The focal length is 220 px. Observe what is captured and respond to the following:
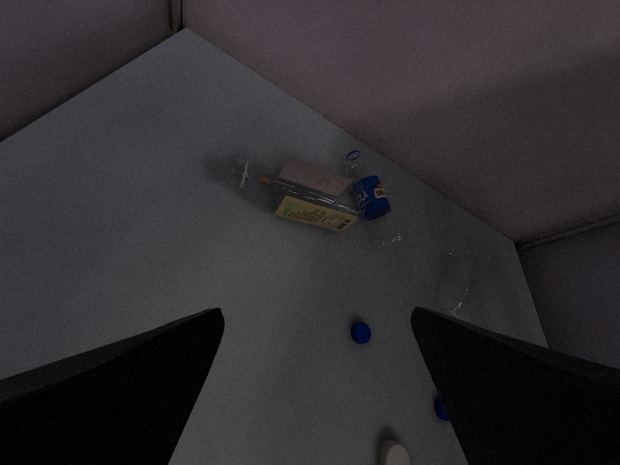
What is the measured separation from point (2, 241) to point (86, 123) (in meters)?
0.174

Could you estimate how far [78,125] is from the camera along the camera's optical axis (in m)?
0.292

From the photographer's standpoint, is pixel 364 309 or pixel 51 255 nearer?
pixel 51 255

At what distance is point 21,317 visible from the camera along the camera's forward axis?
0.665ft

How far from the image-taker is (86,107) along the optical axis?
1.003 ft

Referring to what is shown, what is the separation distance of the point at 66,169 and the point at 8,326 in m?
0.173

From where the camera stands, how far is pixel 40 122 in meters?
0.273

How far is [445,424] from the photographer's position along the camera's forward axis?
355 mm

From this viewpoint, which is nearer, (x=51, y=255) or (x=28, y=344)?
(x=28, y=344)

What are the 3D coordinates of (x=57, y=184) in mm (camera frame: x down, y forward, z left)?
(-55, 256, 289)

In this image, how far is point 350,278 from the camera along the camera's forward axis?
389mm

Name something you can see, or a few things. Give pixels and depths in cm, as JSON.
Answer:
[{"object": "large clear bottle", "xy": [301, 194], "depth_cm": 31.7}, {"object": "clear bottle without label", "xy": [453, 269], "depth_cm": 45.9}]

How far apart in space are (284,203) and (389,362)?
0.300m

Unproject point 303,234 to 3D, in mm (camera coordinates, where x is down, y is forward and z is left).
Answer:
(4, 382, 12)

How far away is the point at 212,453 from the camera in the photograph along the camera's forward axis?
22.2cm

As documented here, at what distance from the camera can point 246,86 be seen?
0.474 m

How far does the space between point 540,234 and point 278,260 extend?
0.923 meters

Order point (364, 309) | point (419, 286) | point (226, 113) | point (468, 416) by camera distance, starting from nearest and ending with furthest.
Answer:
point (468, 416)
point (364, 309)
point (226, 113)
point (419, 286)
